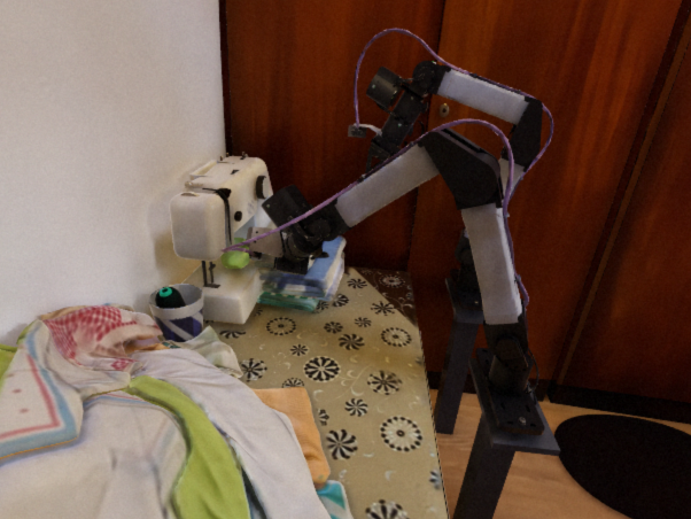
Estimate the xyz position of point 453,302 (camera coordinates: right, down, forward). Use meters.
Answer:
(0.276, 0.110, 1.003)

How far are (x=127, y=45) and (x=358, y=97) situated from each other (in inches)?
21.09

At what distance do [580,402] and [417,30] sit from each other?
1271 millimetres

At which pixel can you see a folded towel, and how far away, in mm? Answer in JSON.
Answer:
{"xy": [319, 292], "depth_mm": 914}

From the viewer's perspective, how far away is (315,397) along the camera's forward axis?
0.683 metres

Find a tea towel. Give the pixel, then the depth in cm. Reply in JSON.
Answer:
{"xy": [21, 417], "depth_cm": 32.5}

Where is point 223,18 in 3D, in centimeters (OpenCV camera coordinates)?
(-29.9, -58.9, 98.6)

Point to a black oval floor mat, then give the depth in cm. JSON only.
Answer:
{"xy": [630, 454], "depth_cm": 115.6}

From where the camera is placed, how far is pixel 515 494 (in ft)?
3.380

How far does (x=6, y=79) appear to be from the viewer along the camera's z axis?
18.00 inches

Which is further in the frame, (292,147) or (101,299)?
(292,147)

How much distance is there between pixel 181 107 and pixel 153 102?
11.2cm

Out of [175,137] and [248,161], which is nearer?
[175,137]

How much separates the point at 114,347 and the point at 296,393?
29.0 cm

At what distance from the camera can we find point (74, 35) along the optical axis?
21.51 inches

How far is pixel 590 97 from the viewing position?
0.959m

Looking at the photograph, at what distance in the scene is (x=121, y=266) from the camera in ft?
2.311

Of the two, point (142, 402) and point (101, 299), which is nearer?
point (142, 402)

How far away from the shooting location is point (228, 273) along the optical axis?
906 millimetres

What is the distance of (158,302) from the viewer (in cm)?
72.8
